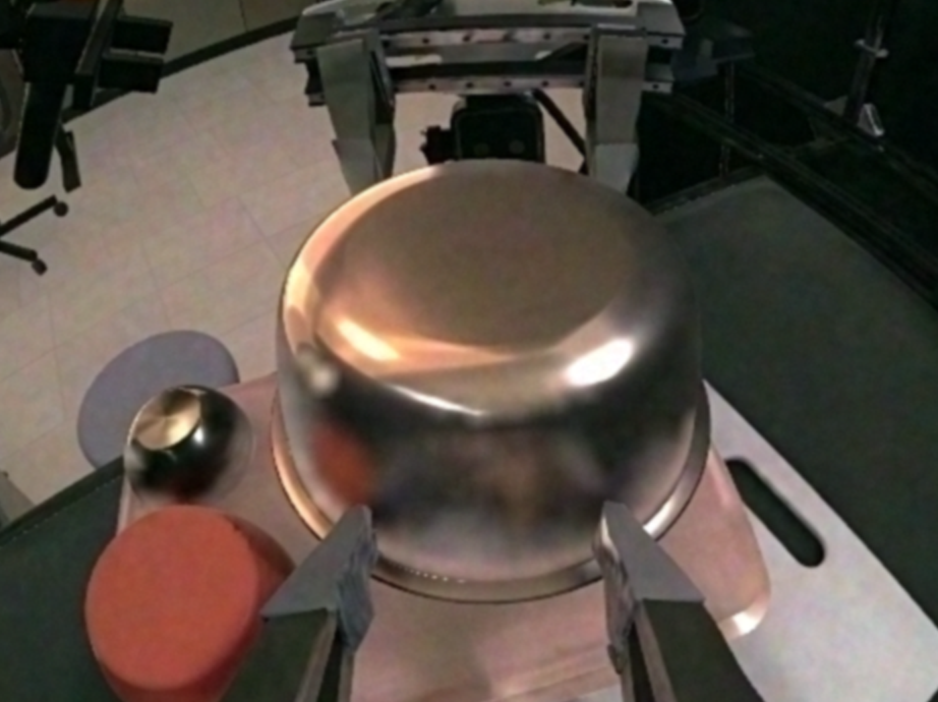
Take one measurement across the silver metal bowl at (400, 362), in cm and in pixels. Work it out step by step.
Physical size ≈ 9.1 cm
Edge pixels: (277, 382), (703, 382)
Size in pixels = 703 - 277 = 426 px
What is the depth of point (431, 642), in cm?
17.8
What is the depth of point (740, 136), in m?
0.546
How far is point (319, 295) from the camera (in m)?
0.127
